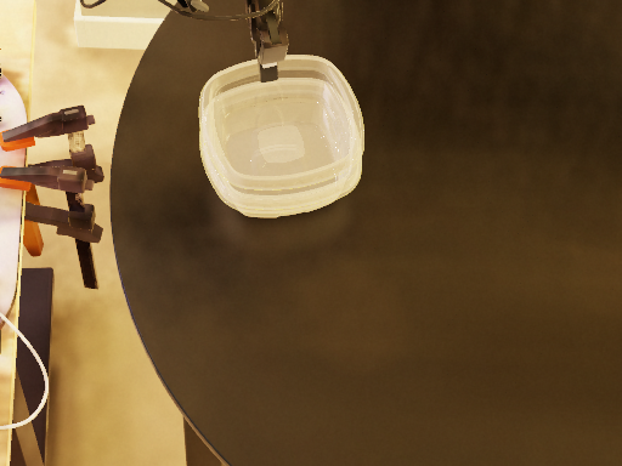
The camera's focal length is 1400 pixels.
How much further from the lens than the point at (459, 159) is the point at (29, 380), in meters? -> 0.55 metres
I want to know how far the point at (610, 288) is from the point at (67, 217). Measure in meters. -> 0.64 metres
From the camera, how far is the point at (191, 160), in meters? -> 1.62 metres
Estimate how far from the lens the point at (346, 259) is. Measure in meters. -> 1.56 metres
